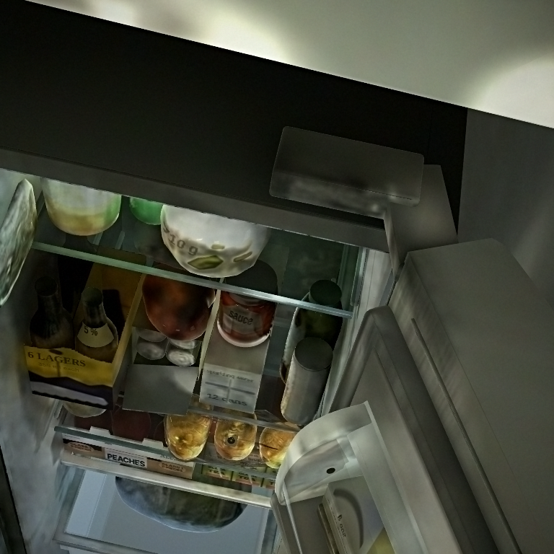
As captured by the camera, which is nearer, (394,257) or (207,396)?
(394,257)

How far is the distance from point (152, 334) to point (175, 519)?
21.56 inches

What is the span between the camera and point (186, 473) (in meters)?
1.687

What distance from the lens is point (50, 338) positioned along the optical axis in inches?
49.46

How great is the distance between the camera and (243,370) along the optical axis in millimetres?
1309

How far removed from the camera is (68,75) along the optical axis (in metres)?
0.900

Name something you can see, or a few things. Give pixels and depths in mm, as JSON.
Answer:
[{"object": "slim can", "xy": [296, 402], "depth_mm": 1342}, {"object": "white carton", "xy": [223, 360], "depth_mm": 1315}, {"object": "beer bottle", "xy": [90, 339], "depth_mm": 1245}]

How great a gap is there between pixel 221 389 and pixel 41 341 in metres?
0.266

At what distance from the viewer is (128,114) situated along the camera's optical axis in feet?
2.880

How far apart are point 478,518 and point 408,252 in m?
0.213

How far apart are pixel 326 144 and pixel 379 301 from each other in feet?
0.572

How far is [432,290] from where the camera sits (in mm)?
740

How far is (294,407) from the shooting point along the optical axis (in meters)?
1.353

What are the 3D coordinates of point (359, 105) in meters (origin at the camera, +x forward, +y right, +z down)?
(0.923, 0.081, -0.169)

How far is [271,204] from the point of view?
833 mm

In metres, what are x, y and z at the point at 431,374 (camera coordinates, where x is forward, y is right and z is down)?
(0.756, 0.125, 0.079)

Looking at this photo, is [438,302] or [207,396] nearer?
[438,302]

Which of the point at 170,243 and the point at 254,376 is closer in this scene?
the point at 170,243
